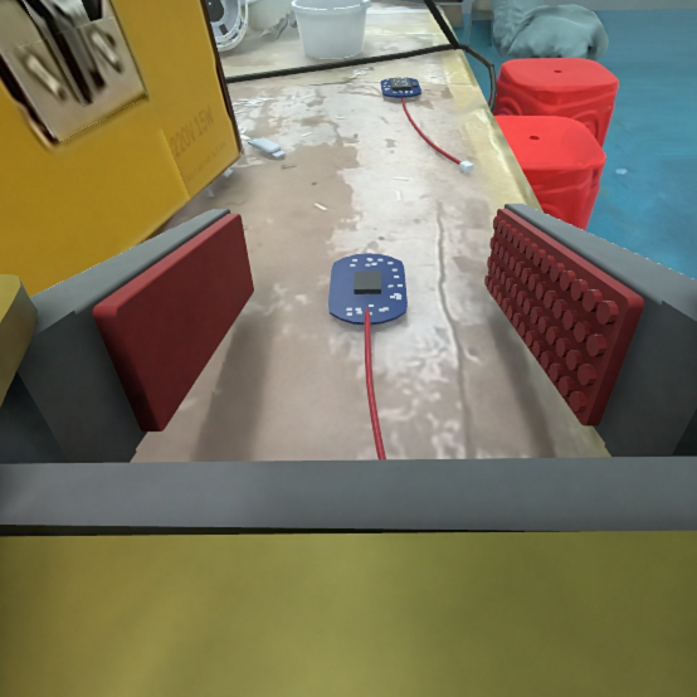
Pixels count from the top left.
Which is closer to where the photo was taken from, the white sleeve near (340, 23) or the point at (554, 79)?
=> the white sleeve near (340, 23)
Which is closer to where the photo was taken from, the red wire near (376, 429) or the black cable near (308, 67)?
=> the red wire
Which is closer to where the photo was taken from, the point at (595, 71) or the blue circuit board near (374, 291)?
=> the blue circuit board near (374, 291)
